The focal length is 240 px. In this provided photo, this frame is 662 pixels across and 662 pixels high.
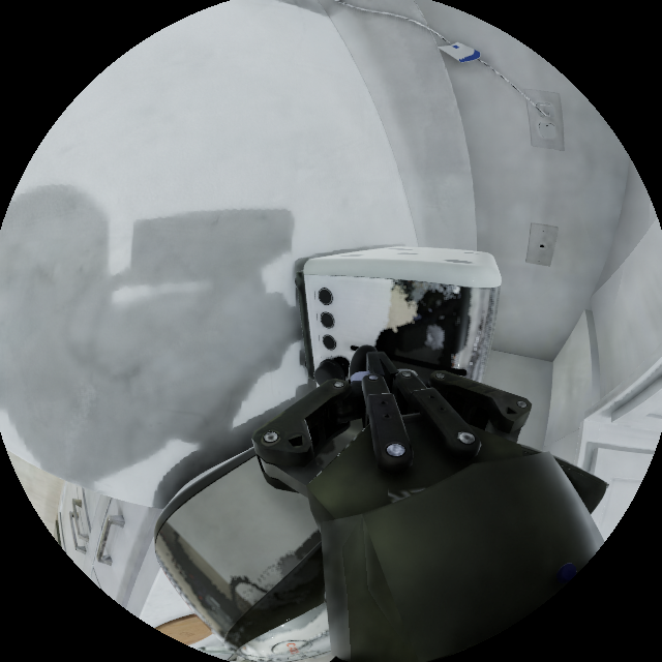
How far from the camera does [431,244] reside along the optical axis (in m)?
0.536

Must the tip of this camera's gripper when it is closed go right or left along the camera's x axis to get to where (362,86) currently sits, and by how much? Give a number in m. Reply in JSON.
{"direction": "right", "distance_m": 0.025}

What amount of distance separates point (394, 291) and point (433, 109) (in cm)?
39.9

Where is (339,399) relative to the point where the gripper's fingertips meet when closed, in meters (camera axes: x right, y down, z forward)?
(-0.027, 0.009, -0.059)

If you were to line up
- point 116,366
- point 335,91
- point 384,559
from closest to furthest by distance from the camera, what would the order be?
point 384,559 < point 116,366 < point 335,91

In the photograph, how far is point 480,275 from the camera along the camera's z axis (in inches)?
5.09

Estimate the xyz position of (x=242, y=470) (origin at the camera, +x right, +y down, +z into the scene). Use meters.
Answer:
(-0.069, 0.109, 0.156)

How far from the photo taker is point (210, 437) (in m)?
0.186

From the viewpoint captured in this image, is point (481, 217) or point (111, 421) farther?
point (481, 217)

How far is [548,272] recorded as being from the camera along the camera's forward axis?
0.404 metres

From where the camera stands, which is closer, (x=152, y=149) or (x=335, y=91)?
(x=152, y=149)

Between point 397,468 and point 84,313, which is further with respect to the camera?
point 84,313

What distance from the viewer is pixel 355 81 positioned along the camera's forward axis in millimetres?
245

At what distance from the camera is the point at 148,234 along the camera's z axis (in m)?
0.120

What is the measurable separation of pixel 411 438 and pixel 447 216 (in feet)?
1.725

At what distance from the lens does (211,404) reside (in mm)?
185

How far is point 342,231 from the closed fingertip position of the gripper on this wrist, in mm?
200

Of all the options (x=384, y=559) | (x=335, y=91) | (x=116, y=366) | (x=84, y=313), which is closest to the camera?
(x=384, y=559)

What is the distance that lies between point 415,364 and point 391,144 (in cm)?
44.7

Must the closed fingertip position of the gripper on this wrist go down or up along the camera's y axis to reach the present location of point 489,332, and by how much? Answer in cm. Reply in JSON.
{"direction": "up", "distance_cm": 2.2}

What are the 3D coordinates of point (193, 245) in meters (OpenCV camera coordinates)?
(-0.103, -0.064, 0.150)

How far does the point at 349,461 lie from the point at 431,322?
0.118 meters

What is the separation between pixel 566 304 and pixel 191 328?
806mm

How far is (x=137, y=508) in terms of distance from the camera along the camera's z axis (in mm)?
204

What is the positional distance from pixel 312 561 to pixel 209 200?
0.834ft

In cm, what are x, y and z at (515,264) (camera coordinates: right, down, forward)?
(46.0, -16.6, 45.4)

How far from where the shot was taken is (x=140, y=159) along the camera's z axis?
0.095 meters
